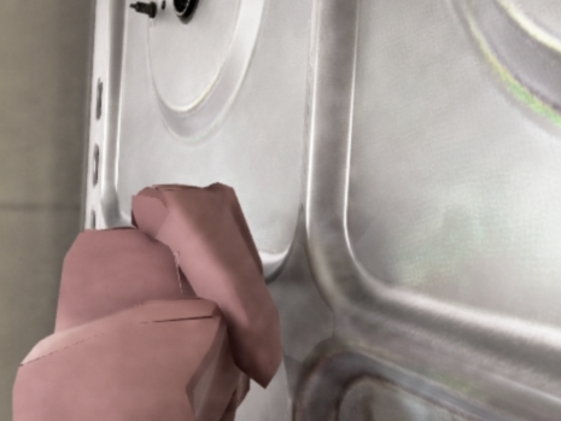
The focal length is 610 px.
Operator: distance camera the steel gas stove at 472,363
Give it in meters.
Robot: roughly 0.129m
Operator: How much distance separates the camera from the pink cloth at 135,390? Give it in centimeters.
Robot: roughly 14.4cm
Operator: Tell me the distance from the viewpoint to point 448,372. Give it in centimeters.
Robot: roughly 13.5cm
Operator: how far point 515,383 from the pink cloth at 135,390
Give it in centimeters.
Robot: roughly 8.4cm
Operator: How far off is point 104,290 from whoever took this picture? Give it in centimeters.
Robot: roughly 18.6cm
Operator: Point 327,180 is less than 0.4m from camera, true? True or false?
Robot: true
